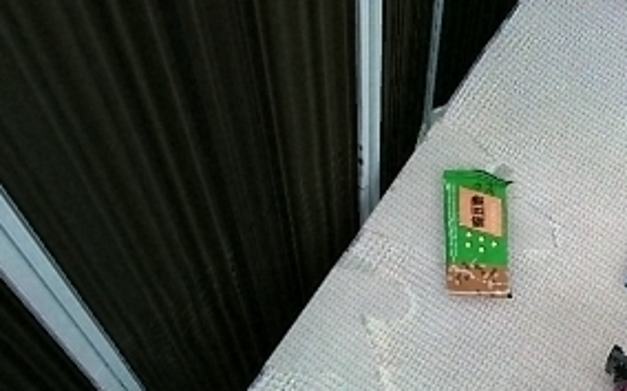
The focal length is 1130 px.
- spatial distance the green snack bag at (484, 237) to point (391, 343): 22 cm
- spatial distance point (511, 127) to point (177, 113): 78 cm
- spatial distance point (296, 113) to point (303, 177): 19 cm
